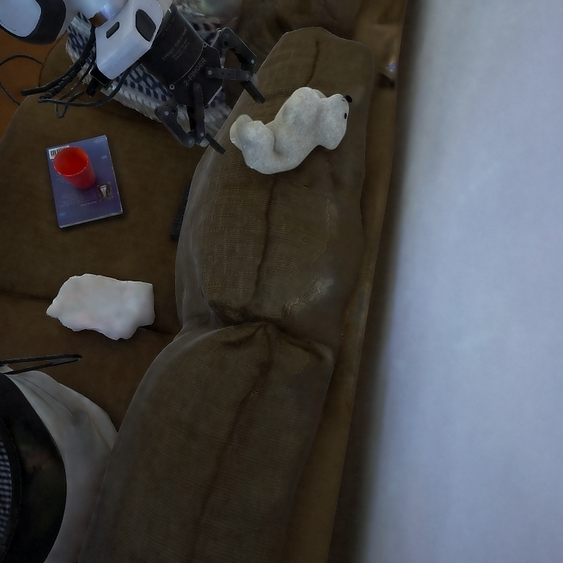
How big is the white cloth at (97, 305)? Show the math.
Actual size ~ 21.7 cm
Edge pixels: (53, 299), (154, 314)
Size in pixels = sqrt((154 - 53)**2 + (314 - 299)**2) = 102 px
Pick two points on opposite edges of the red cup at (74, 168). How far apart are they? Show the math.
Actual size ~ 7.8 cm
Edge pixels: (66, 179), (87, 155)
Size in pixels = sqrt((87 - 66)**2 + (179 - 155)**2) = 32 px
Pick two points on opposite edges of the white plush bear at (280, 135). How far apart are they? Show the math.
Actual size ~ 16.7 cm
Edge pixels: (242, 153), (348, 104)
Size in pixels = sqrt((348 - 242)**2 + (153 - 104)**2) = 117 px
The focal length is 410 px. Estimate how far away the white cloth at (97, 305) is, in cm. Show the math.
Distance from the camera = focal length * actual size / size in pixels = 410 * 21.7 / 102 = 87.2 cm
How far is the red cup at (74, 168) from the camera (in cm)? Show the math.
Distance from the camera = focal length * actual size / size in pixels = 410 * 7.8 / 32 = 99.9 cm
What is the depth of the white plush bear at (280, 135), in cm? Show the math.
Distance from the camera = focal length * actual size / size in pixels = 410 * 16.7 / 117 = 58.5 cm
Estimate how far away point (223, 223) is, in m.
0.636
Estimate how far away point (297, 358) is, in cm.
53.4
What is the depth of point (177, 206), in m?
1.058
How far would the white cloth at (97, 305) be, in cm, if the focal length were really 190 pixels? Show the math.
Distance from the camera = focal length * actual size / size in pixels = 190 * 21.7 / 102 = 40.4 cm
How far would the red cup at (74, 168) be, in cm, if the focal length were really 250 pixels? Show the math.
Distance from the camera = focal length * actual size / size in pixels = 250 * 7.8 / 32 = 60.9 cm
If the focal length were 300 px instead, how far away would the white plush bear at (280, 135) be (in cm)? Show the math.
Distance from the camera = focal length * actual size / size in pixels = 300 * 16.7 / 117 = 42.8 cm
